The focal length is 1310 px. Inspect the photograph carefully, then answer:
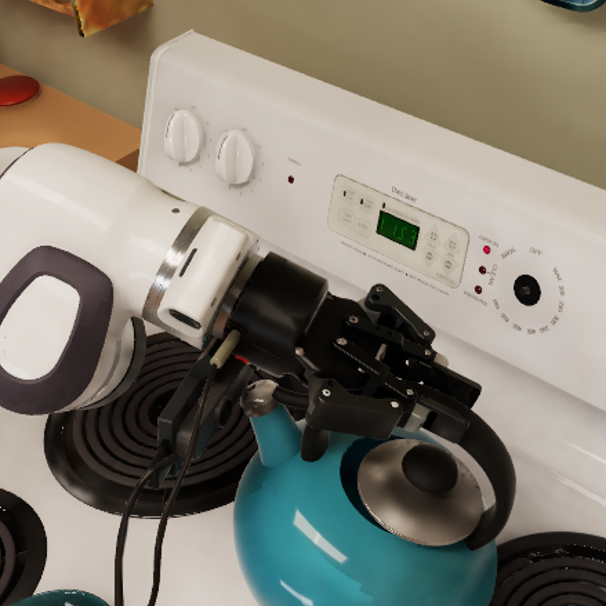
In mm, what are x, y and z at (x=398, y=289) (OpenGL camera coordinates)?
(82, 12, -1133)

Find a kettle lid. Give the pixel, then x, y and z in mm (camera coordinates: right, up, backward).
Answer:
(425, 504), at (87, -141, -938)

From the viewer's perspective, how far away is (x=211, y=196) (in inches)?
50.11

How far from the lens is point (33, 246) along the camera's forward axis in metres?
0.879

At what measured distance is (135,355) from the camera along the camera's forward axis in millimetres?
986

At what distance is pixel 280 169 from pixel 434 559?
0.419 meters

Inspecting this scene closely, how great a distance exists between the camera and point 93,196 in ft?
2.871

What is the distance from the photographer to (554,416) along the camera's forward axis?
1154 mm

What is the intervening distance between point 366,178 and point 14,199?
356 mm

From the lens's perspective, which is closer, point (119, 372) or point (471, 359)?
point (119, 372)

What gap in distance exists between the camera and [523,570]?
104.1cm

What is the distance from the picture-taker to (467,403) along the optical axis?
0.918 meters

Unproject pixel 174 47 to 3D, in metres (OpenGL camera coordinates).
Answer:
(-0.128, 0.254, -1.293)

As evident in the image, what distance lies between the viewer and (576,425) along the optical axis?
1140 mm

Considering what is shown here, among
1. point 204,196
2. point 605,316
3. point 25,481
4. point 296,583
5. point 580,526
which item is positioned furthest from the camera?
point 204,196

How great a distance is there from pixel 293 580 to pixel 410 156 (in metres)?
0.372

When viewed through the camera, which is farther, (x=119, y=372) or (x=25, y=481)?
(x=25, y=481)

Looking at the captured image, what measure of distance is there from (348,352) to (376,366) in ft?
0.067
